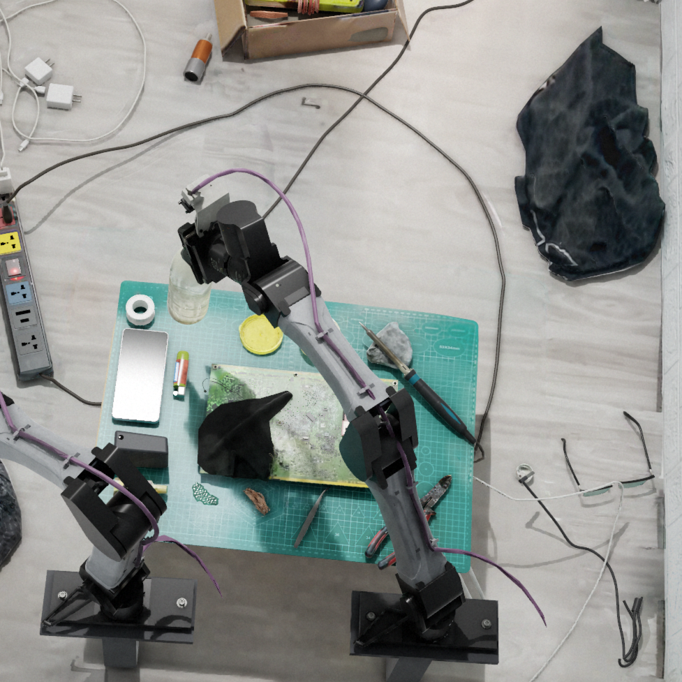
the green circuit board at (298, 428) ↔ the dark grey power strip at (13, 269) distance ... 0.66 metres
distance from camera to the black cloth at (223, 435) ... 2.43 metres
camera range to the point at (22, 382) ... 2.72 metres
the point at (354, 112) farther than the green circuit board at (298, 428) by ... 0.59 metres
